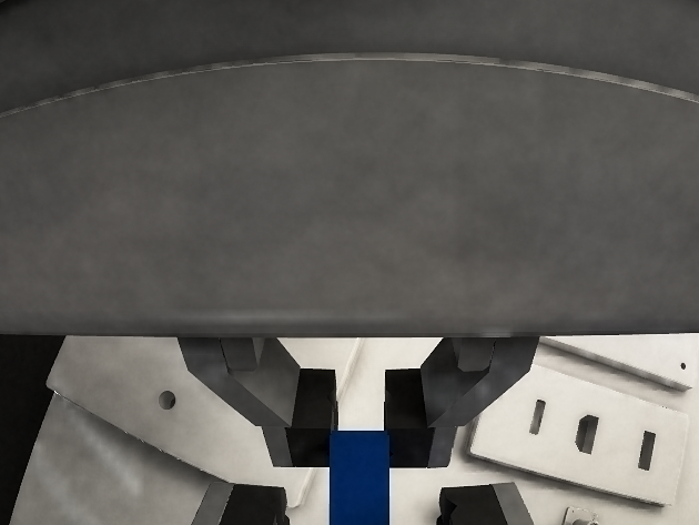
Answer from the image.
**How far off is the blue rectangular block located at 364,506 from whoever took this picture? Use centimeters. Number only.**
8

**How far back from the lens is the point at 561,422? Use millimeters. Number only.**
186

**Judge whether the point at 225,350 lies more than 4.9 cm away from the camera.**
Yes

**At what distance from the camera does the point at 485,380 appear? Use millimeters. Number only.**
76

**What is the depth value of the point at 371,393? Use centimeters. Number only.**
20

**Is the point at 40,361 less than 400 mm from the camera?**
Yes

